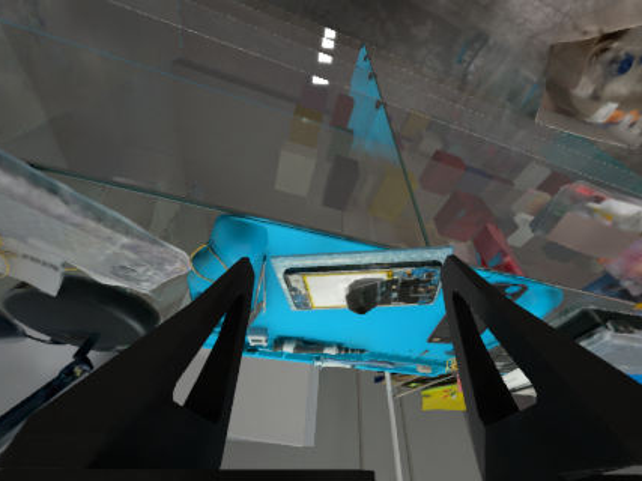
nearer item, the point at (x=324, y=363) vs the point at (x=489, y=381) - The point at (x=489, y=381).
nearer item, the plastic pack at (x=611, y=215) vs the cardboard box at (x=621, y=15) - The plastic pack.
nearer item, the point at (x=626, y=21) vs the point at (x=390, y=319) - The point at (x=390, y=319).
